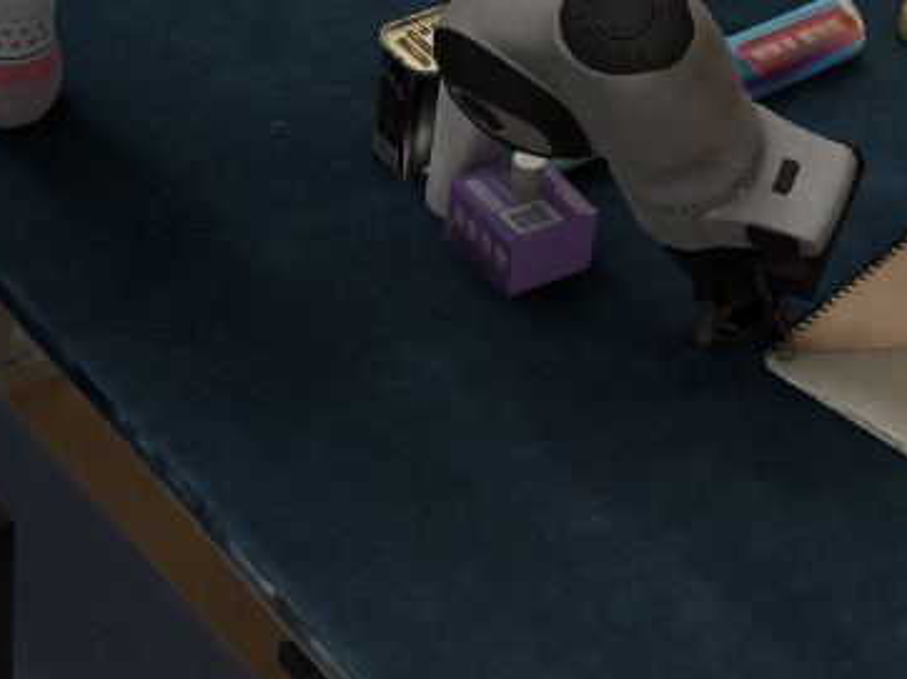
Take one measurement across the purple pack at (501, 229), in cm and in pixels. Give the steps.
Real span ≈ 8.9 cm
Endpoints: (453, 246), (588, 201)
Apparent span = √((588 - 453)² + (246 - 201)²) = 142 px
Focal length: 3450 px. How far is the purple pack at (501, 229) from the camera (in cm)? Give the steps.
Distance from the camera = focal length × real span / apparent span = 3450 × 8.9 / 142 = 216.2 cm
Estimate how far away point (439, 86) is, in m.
2.13
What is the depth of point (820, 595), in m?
1.96
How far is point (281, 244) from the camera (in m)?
2.11
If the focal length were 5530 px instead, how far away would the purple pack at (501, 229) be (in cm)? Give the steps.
Distance from the camera = focal length × real span / apparent span = 5530 × 8.9 / 142 = 346.6 cm
